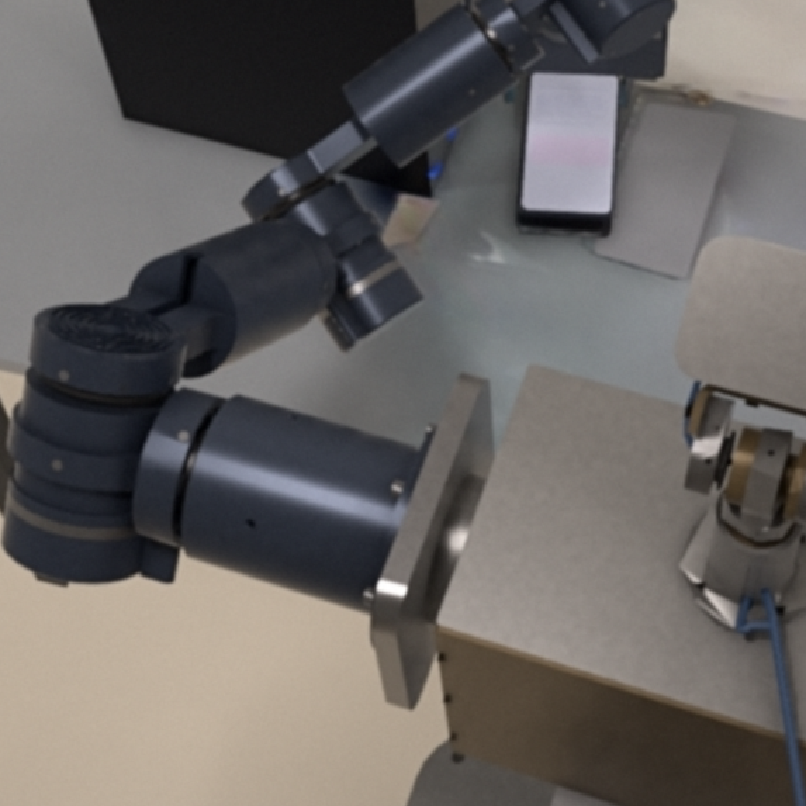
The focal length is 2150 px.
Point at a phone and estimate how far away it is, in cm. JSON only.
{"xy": [573, 151], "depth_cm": 188.6}
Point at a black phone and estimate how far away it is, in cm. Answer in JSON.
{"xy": [546, 227], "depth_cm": 185.8}
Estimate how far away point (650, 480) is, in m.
1.16
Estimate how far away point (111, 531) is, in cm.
128.8
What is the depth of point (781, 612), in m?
1.10
